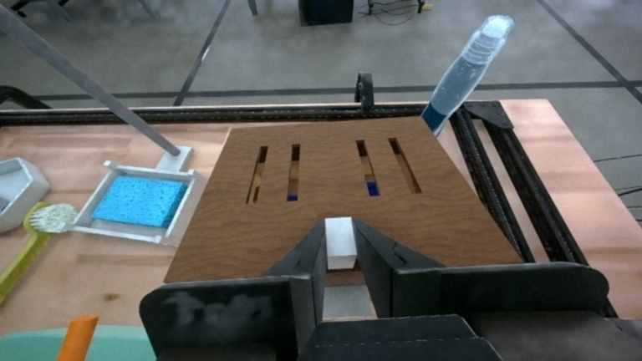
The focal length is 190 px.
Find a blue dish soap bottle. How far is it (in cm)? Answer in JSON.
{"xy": [438, 109], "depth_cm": 21.6}
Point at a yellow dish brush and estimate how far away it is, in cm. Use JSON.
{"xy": [42, 226], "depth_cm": 23.6}
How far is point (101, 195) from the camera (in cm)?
26.3
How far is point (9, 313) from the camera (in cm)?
22.1
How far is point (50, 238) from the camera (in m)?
0.259
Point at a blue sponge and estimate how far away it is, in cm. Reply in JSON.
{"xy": [133, 207], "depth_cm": 24.9}
